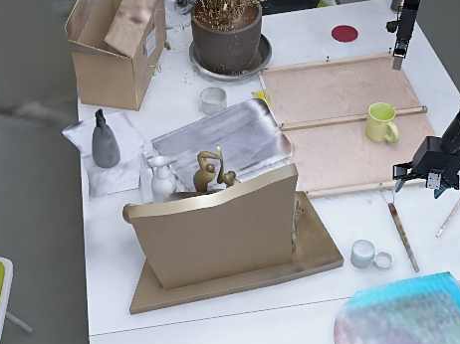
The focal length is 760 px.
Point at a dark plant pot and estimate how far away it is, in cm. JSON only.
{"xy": [226, 44], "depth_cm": 237.5}
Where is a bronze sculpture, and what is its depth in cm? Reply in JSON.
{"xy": [245, 226], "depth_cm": 182.5}
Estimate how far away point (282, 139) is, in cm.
230.6
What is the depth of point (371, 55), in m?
2.52
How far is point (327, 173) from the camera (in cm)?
221.5
